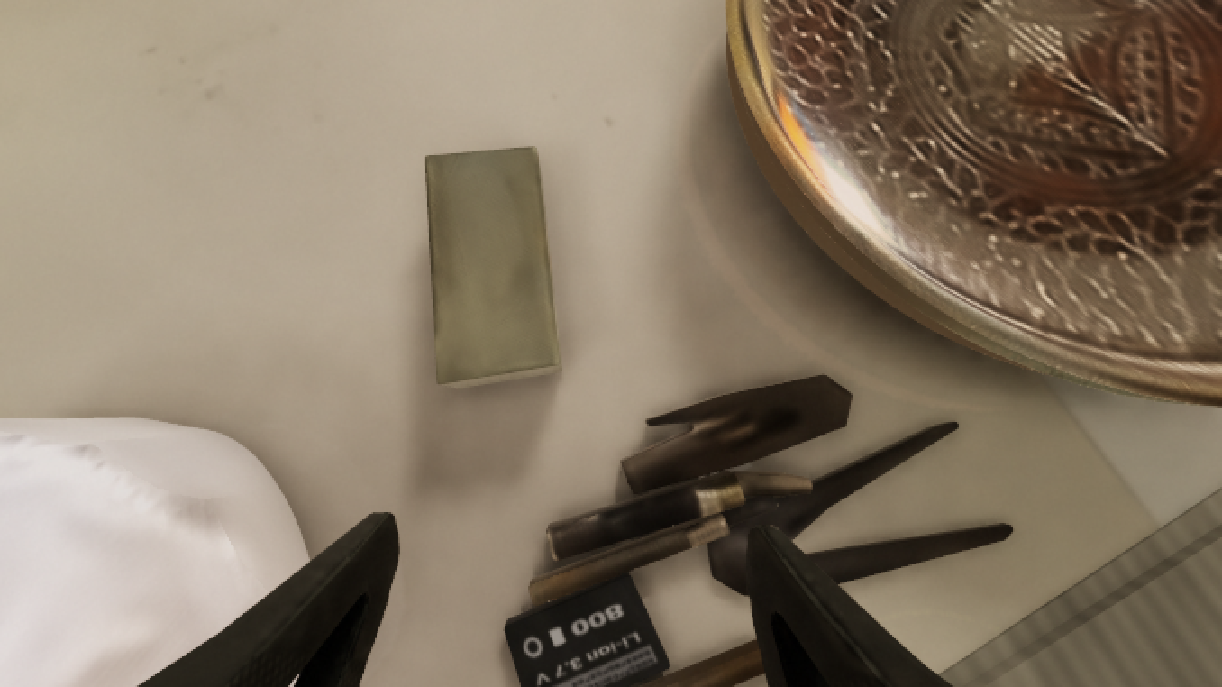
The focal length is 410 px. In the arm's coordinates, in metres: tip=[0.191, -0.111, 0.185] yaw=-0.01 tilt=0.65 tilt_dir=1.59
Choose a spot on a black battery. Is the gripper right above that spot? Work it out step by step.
Black battery: at (579, 628)
Spot straight below the gripper: (575, 474)
Error right in the picture ≈ 0.004 m
Error up in the picture ≈ -0.057 m
Picture right, in the arm's axes = (cos(yaw), sin(yaw)) = (cos(-0.01), sin(-0.01)) = (1.000, -0.010)
Picture up, in the arm's axes = (-sin(yaw), cos(yaw)) = (0.010, 1.000)
Move = error right × picture right + error up × picture up = 0.004 × (1.000, -0.010) + (-0.057) × (0.010, 1.000) = (0.003, -0.057) m
Goal = tip + move = (0.191, -0.111) + (0.003, -0.057) = (0.194, -0.168) m
Distance to move = √(0.003² + (-0.057)²) = 0.057 m
Lined up (within 0.02 m)? 0.057 ≥ 0.02, so no
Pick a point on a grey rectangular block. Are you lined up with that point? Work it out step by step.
Grey rectangular block: at (501, 271)
Spot straight below the gripper: (575, 474)
Error right in the picture ≈ -0.035 m
Error up in the picture ≈ 0.086 m
Picture right, in the arm's axes = (cos(yaw), sin(yaw)) = (cos(-0.01), sin(-0.01)) = (1.000, -0.010)
Picture up, in the arm's axes = (-sin(yaw), cos(yaw)) = (0.010, 1.000)
Move = error right × picture right + error up × picture up = -0.035 × (1.000, -0.010) + 0.086 × (0.010, 1.000) = (-0.034, 0.086) m
Goal = tip + move = (0.191, -0.111) + (-0.034, 0.086) = (0.157, -0.025) m
Distance to move = √((-0.034)² + 0.086²) = 0.092 m
Lined up (within 0.02 m)? 0.092 ≥ 0.02, so no
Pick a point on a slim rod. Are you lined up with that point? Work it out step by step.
Slim rod: at (619, 559)
Spot straight below the gripper: (575, 474)
Error right in the picture ≈ 0.019 m
Error up in the picture ≈ -0.031 m
Picture right, in the arm's axes = (cos(yaw), sin(yaw)) = (cos(-0.01), sin(-0.01)) = (1.000, -0.010)
Picture up, in the arm's axes = (-sin(yaw), cos(yaw)) = (0.010, 1.000)
Move = error right × picture right + error up × picture up = 0.019 × (1.000, -0.010) + (-0.031) × (0.010, 1.000) = (0.019, -0.031) m
Goal = tip + move = (0.191, -0.111) + (0.019, -0.031) = (0.210, -0.142) m
Distance to move = √(0.019² + (-0.031)²) = 0.036 m
Lined up (within 0.02 m)? 0.036 ≥ 0.02, so no
